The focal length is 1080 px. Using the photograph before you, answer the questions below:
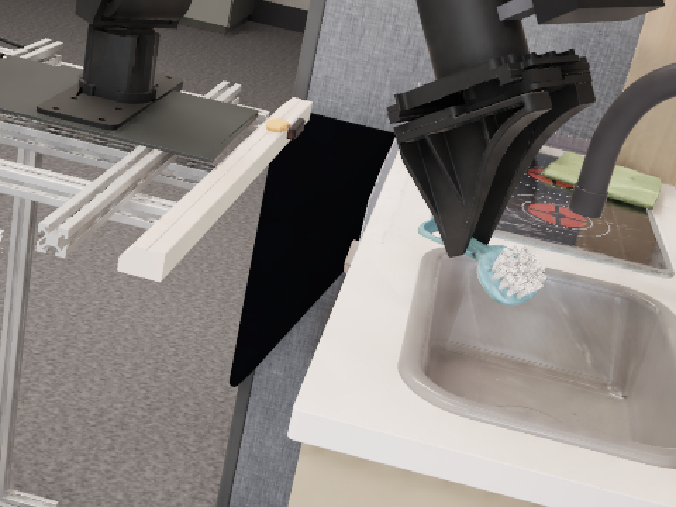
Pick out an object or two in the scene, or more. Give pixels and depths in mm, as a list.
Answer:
- blue utensil (503, 262): 631 mm
- green cloth (649, 188): 1036 mm

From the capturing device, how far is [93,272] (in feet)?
6.976

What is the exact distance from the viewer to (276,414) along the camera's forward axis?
1.407 meters

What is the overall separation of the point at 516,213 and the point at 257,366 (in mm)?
577

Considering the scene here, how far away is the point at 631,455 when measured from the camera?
1.857ft

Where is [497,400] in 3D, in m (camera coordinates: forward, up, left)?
(0.734, -0.100, -0.109)

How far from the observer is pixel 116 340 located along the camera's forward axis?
1.895 m

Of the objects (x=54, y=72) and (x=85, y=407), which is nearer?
(x=54, y=72)

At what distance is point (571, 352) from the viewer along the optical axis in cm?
78.6

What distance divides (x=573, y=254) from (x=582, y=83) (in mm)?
250

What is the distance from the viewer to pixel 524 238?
845 millimetres

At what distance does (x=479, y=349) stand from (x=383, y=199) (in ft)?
0.521

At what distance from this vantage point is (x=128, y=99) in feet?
3.102

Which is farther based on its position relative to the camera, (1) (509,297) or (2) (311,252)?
(2) (311,252)

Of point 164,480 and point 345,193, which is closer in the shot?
point 345,193

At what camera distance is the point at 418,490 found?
0.564 meters

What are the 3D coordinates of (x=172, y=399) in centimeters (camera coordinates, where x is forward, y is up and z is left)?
(175.2, -23.7, 26.9)

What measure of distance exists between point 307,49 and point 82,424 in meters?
0.727
